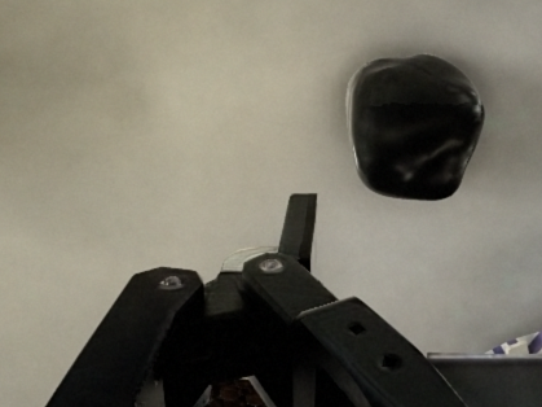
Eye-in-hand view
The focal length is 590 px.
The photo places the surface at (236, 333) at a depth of 11 centimetres.
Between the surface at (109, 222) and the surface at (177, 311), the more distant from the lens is the surface at (109, 222).
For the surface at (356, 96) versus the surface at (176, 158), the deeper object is the surface at (176, 158).
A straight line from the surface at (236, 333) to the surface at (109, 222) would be 20 centimetres long.
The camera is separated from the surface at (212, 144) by 28 centimetres.
